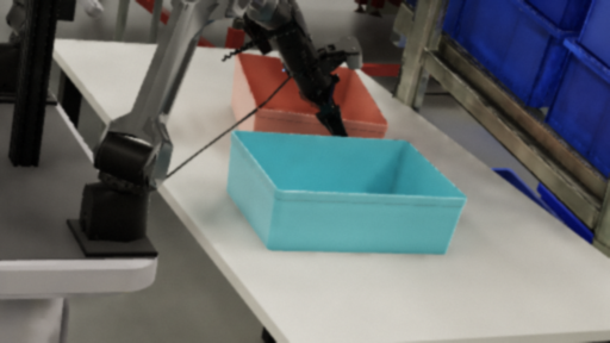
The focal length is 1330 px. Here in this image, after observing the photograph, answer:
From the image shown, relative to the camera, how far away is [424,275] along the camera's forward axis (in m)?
1.991

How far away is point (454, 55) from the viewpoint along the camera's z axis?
8.762 feet

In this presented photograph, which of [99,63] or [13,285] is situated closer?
[13,285]

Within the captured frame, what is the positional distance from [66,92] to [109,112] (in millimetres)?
359

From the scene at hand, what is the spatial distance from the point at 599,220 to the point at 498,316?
1.482ft

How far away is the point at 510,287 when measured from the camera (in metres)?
2.012

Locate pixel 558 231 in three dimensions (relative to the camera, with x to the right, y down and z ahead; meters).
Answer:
(0.432, 0.103, 2.268)

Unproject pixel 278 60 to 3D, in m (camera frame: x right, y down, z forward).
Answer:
(-0.051, -0.214, 2.549)

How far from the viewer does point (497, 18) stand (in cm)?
262.7

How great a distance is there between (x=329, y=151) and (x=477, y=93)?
0.500 m

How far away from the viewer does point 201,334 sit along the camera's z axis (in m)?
3.186

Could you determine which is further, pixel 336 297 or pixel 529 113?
pixel 529 113

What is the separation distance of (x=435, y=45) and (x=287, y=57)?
0.602m

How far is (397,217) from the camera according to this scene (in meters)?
2.013

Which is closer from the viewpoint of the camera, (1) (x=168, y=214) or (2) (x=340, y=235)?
(2) (x=340, y=235)

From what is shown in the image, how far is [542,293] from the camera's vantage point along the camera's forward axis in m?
2.015

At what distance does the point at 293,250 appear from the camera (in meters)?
1.978
